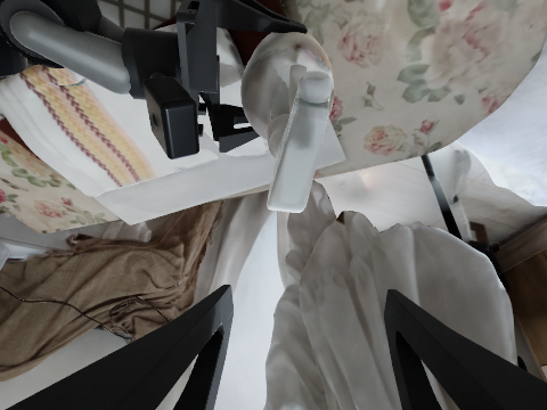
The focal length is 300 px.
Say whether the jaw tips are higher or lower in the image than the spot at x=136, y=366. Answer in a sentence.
The jaw tips are higher in the image.
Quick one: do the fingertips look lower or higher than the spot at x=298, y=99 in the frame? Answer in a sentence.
The fingertips are lower in the frame.
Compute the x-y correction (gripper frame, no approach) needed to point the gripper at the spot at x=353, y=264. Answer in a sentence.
Aligning the claw with the spot at x=353, y=264 in the gripper's own frame takes 76 mm right and 195 mm down.
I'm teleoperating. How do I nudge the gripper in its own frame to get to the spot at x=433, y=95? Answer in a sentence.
You'd move 159 mm right, 50 mm up and 331 mm forward.
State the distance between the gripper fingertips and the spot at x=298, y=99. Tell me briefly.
Around 91 mm, I'd say.
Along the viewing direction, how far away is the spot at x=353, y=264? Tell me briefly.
Maybe 470 mm.
